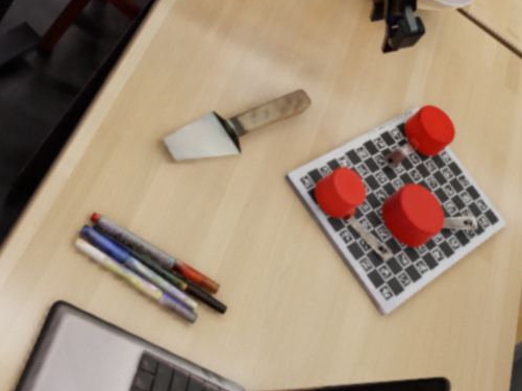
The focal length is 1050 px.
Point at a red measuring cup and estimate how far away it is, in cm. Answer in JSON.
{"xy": [406, 224], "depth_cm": 126.8}
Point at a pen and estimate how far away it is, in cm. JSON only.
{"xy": [187, 312], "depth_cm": 105.2}
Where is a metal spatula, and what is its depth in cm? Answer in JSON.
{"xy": [207, 136], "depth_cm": 121.2}
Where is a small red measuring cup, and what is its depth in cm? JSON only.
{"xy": [340, 188], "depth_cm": 122.5}
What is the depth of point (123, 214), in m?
1.09
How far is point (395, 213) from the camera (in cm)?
127.7
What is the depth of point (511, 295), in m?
1.36
